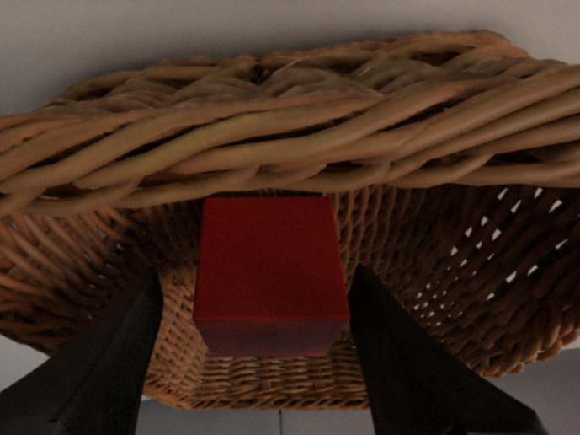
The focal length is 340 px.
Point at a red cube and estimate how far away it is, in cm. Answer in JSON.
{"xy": [248, 278], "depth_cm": 11.2}
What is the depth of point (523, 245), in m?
0.11
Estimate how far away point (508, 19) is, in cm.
9.5
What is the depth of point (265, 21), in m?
0.10
